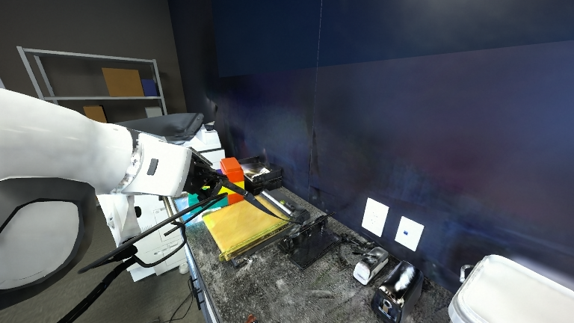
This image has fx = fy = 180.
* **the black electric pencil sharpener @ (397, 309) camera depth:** 48.9 centimetres
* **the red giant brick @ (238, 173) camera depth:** 101.5 centimetres
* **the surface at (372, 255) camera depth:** 65.1 centimetres
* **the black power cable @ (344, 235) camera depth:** 82.0 centimetres
